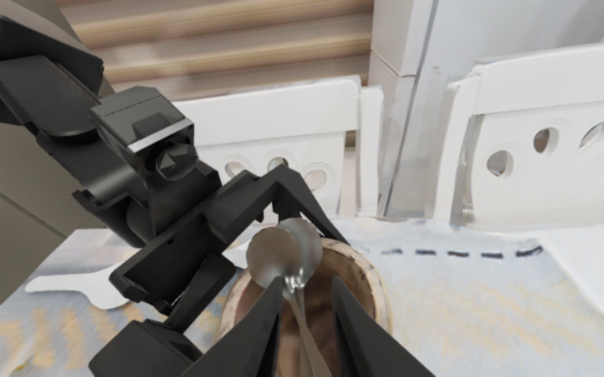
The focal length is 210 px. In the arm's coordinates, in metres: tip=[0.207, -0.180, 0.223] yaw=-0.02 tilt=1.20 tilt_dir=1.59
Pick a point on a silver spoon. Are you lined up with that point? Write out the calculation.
Silver spoon: at (266, 258)
Going straight down, the gripper lands at: (320, 348)
Gap right in the picture: about -0.028 m
Gap up in the picture: about 0.025 m
Picture right, in the arm's axes = (cos(yaw), sin(yaw)) = (cos(-0.02), sin(-0.02)) = (1.000, -0.020)
Picture up, in the arm's axes = (-sin(yaw), cos(yaw)) = (0.020, 1.000)
Move = gap right * picture right + gap up * picture up = -0.028 * (1.000, -0.020) + 0.025 * (0.020, 1.000) = (-0.028, 0.026) m
Goal = tip + move = (0.207, -0.180) + (-0.028, 0.026) = (0.179, -0.154) m
Length of the move = sqrt((-0.028)^2 + 0.026^2) = 0.038 m
Lined up (within 0.02 m)? 0.038 >= 0.02, so no
